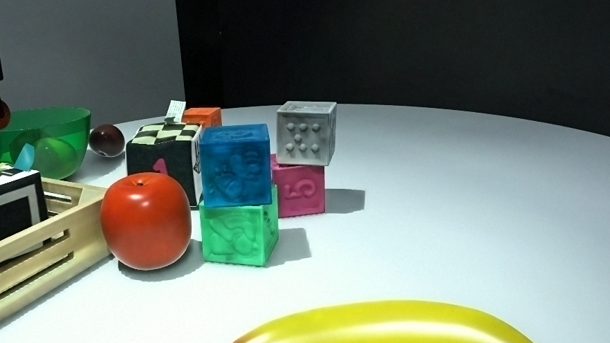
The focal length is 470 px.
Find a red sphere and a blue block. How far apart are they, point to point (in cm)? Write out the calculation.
Red sphere: at (135, 218), depth ≈ 35.6 cm
Blue block: at (243, 178), depth ≈ 36.7 cm
Gap in the image plane ≈ 8.7 cm
Depth gap = 36.7 − 35.6 = 1.1 cm
Distance = √(gap in the image plane² + depth gap²) = √(8.7² + 1.1²) = 8.8 cm
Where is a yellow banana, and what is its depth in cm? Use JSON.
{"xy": [371, 340], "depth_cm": 25.2}
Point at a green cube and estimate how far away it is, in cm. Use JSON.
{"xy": [236, 235], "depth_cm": 38.6}
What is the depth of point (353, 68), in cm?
122.5
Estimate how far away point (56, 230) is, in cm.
36.6
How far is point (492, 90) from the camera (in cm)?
92.8
